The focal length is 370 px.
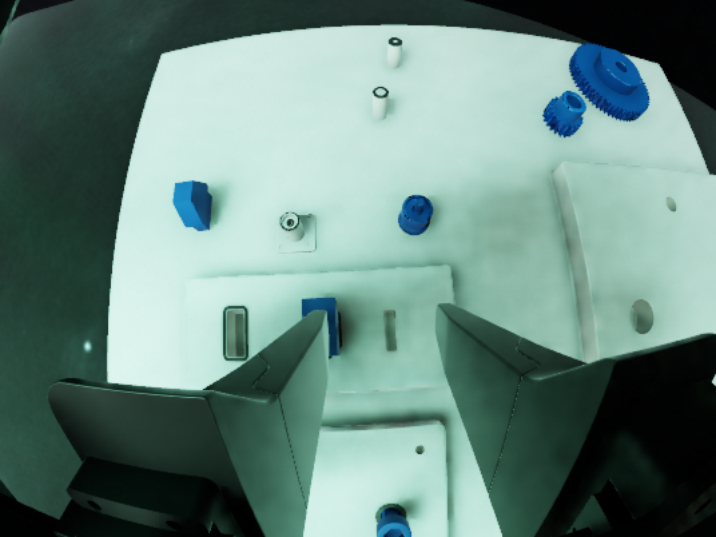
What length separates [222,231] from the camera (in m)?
0.167

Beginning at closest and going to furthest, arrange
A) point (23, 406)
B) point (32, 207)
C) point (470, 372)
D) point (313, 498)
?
point (470, 372) → point (313, 498) → point (23, 406) → point (32, 207)

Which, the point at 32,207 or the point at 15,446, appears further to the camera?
the point at 32,207

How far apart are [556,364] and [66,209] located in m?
0.256

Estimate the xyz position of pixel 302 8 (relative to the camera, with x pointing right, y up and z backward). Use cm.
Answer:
(-4.0, 18.2, -21.3)

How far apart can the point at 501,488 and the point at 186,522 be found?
2.50 inches

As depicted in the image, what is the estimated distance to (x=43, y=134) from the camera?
7.72 inches

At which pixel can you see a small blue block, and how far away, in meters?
[193, 195], 0.146 meters

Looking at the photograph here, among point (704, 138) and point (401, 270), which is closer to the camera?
point (401, 270)

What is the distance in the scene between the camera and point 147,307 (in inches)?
6.25

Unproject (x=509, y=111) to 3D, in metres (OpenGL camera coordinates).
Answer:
(0.085, 0.087, -0.182)

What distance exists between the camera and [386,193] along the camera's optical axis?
0.559 ft

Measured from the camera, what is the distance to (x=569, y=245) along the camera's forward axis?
0.525ft

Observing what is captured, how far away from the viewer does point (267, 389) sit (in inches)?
2.42

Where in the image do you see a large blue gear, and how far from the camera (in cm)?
[617, 100], 17.5 cm

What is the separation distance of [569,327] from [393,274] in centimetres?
8.9

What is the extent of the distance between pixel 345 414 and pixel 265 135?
141mm

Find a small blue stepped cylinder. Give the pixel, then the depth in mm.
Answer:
(417, 219), 153 mm

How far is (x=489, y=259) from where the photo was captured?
0.532 feet

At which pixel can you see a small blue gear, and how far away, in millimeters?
(572,110), 160 millimeters

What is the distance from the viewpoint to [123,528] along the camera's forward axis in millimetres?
36
